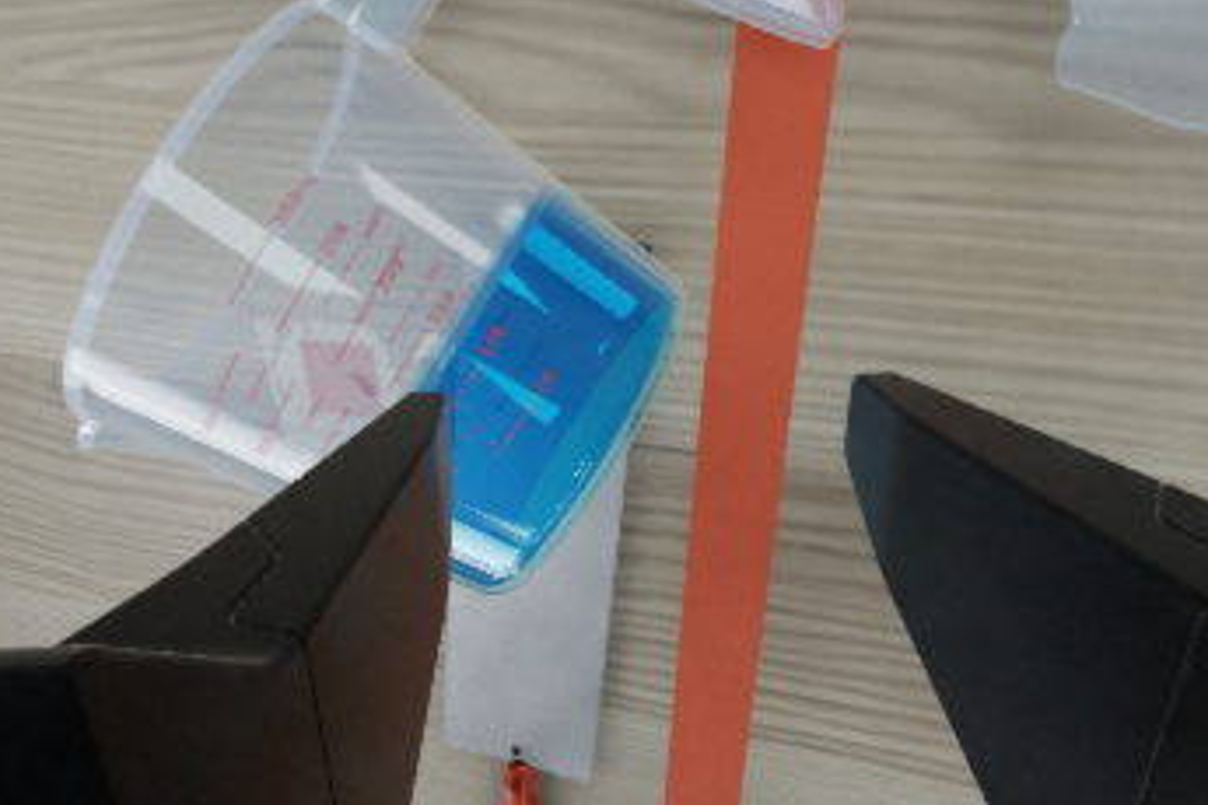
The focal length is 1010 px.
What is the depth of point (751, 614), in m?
0.248
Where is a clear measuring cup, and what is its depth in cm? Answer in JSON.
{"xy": [344, 271], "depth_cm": 15.6}
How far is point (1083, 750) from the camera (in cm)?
7.2
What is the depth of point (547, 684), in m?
0.270
